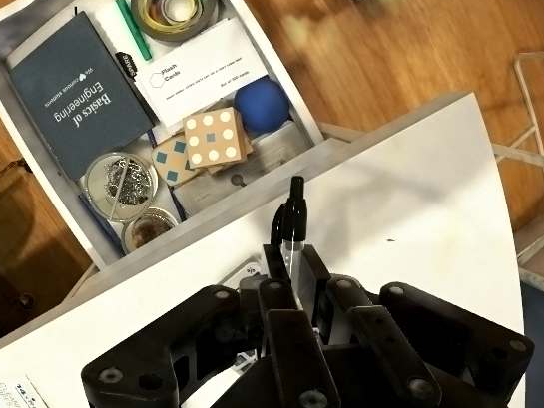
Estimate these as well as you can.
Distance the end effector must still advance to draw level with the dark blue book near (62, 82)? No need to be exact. 0.30 m.
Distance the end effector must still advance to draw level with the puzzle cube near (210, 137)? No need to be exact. 0.23 m.
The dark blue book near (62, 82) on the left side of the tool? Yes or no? Yes.
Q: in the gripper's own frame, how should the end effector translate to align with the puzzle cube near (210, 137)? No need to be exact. Left 0.04 m, then up 0.03 m.
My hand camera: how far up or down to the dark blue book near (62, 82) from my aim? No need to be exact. Up 0.10 m.
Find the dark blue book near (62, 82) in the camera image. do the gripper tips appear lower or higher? Lower.
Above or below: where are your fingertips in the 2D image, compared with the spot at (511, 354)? Above.
